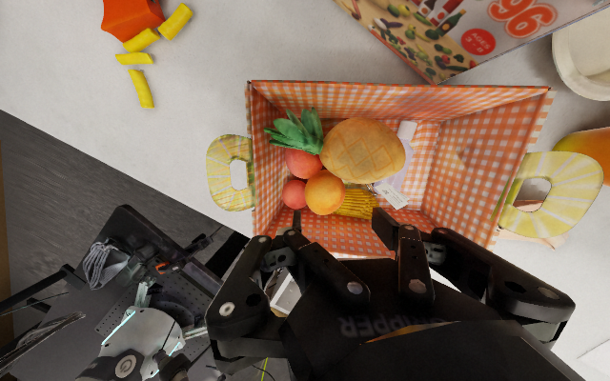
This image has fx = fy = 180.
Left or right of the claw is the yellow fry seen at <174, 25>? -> Left
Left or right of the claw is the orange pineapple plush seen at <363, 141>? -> Right
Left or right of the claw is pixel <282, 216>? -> Left
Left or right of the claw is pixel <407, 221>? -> Right
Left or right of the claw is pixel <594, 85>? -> Right
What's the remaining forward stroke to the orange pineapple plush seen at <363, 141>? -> 3.4 cm
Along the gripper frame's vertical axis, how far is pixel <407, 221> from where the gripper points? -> Down: 4.8 cm
